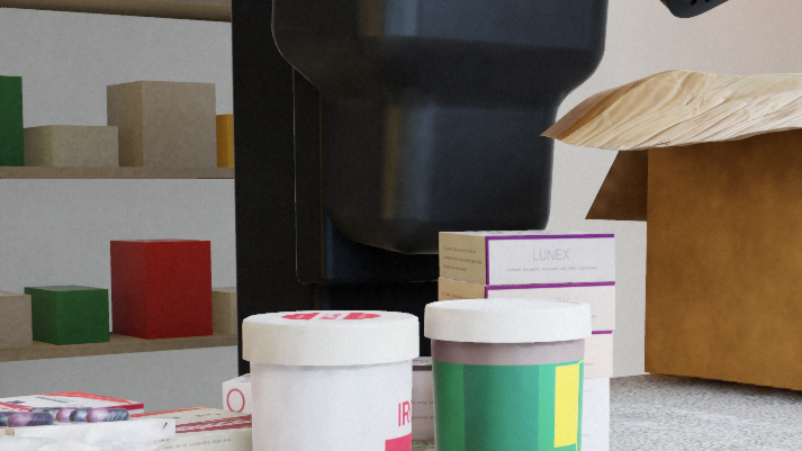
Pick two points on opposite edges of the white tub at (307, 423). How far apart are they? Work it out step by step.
True span ≈ 7.2 cm
Opposite edges: (253, 445), (411, 443)
Span in pixels = √((411 - 253)² + (445 - 443)²) = 158 px
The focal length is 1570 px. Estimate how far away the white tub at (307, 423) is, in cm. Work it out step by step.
Distance from the camera = focal length × true span / span in pixels = 1570 × 7.2 / 158 = 71.5 cm
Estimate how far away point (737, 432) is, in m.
0.992
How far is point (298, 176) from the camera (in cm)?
145.3
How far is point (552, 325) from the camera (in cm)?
74.3
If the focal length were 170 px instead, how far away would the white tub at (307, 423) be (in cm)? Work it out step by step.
Distance from the camera = focal length × true span / span in pixels = 170 × 7.2 / 158 = 7.7 cm
